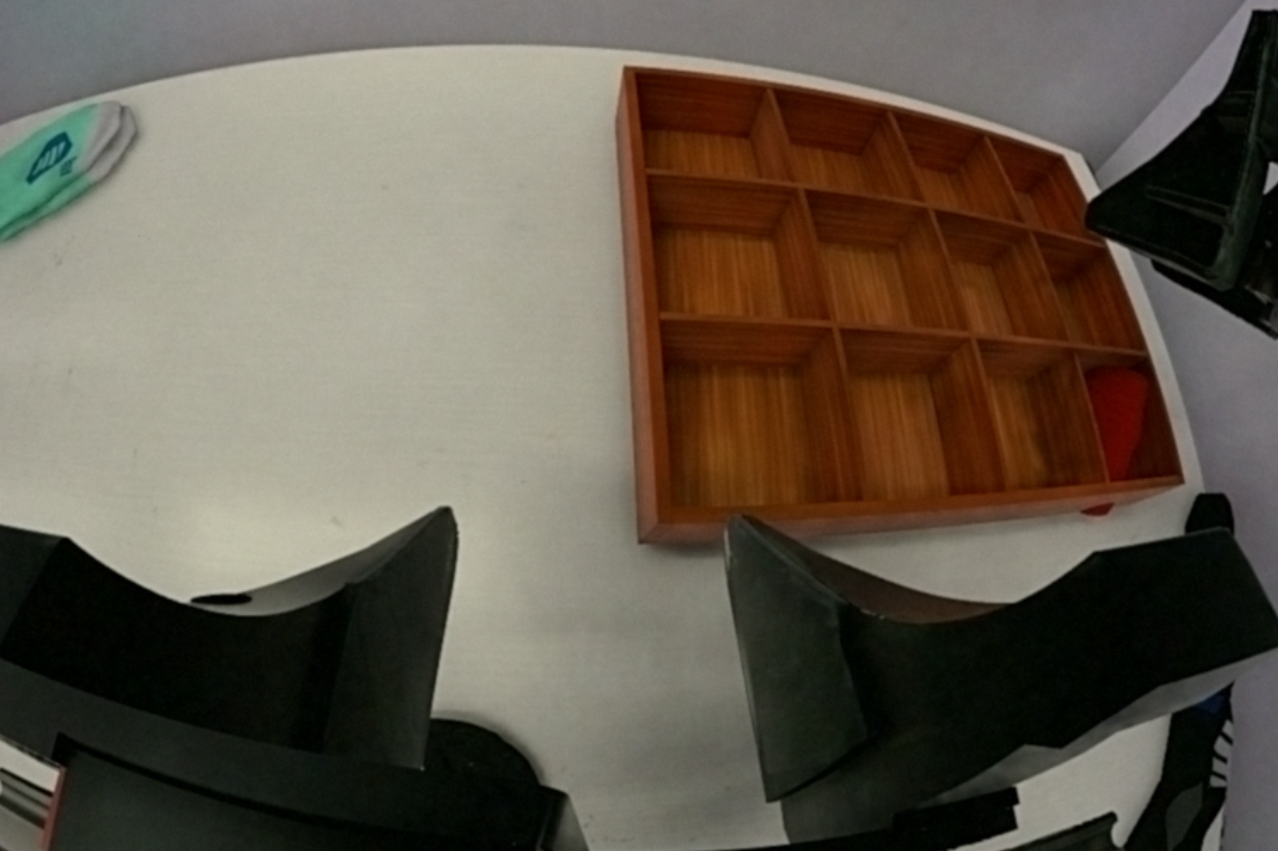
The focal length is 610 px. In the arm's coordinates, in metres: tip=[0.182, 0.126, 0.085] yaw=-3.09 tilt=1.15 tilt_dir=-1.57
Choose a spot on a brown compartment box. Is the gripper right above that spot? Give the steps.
Brown compartment box: at (952, 348)
Spot straight below the gripper: (566, 573)
Gap right in the image ≈ 0.198 m
Gap up in the image ≈ 0.102 m
Image right, in the arm's axes = (cos(yaw), sin(yaw)) = (cos(-3.09), sin(-3.09)) = (-0.999, -0.052)
Image up, in the arm's axes = (-sin(yaw), cos(yaw)) = (0.052, -0.999)
Move = gap right × image right + gap up × image up = 0.198 × (-0.999, -0.052) + 0.102 × (0.052, -0.999) = (-0.192, -0.112) m
Goal = tip + move = (0.182, 0.126) + (-0.192, -0.112) = (-0.010, 0.014) m
Distance to move = √((-0.192)² + (-0.112)²) = 0.222 m
Lined up (within 0.02 m)? 0.222 ≥ 0.02, so no
